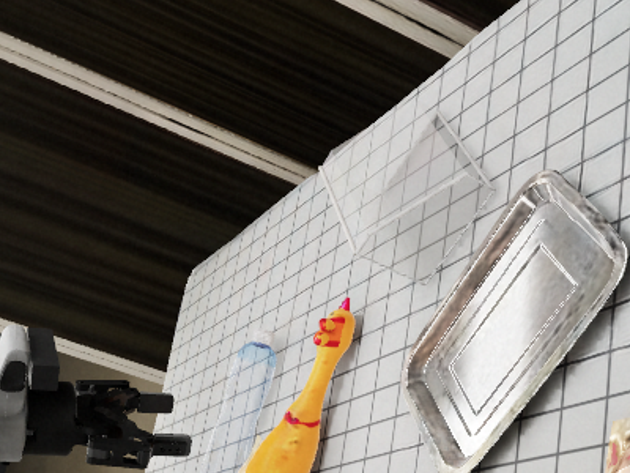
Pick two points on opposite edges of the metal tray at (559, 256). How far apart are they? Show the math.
Real size ≈ 25.6 cm
Edge pixels: (420, 435), (593, 205)
Size in the image = √((593 - 420)² + (435 - 205)²) = 288 px
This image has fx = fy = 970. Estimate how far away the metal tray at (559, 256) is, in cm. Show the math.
Depth = focal length × real size / size in the image = 970 × 25.6 / 288 = 86.2 cm
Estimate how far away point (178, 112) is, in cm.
194.2
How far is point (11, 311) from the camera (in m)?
2.025
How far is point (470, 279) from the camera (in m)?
0.931
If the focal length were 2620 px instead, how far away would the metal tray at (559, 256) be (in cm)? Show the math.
Depth = focal length × real size / size in the image = 2620 × 25.6 / 288 = 232.9 cm
